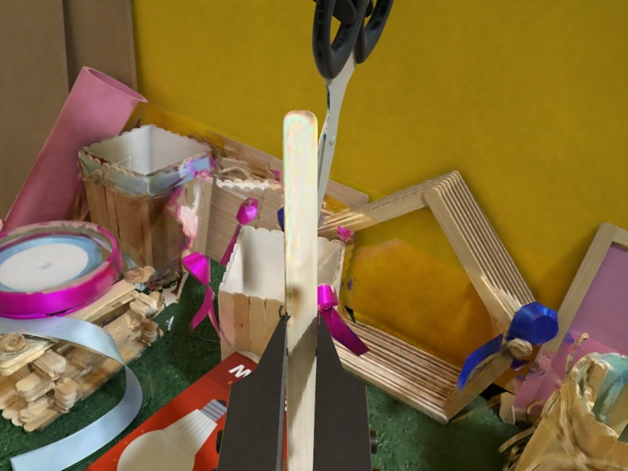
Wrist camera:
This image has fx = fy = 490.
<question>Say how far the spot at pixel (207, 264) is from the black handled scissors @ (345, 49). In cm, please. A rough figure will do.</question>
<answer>roughly 15 cm</answer>
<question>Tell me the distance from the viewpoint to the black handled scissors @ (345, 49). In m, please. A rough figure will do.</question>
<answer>roughly 0.20 m</answer>
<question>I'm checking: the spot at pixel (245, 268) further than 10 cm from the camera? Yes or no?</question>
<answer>yes</answer>
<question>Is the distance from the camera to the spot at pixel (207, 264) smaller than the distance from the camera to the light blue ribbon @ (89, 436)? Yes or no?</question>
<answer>yes</answer>
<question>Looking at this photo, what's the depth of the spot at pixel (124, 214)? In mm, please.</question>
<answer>roughly 441 mm</answer>
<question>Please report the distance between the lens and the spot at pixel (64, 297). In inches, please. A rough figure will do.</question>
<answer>roughly 13 in</answer>
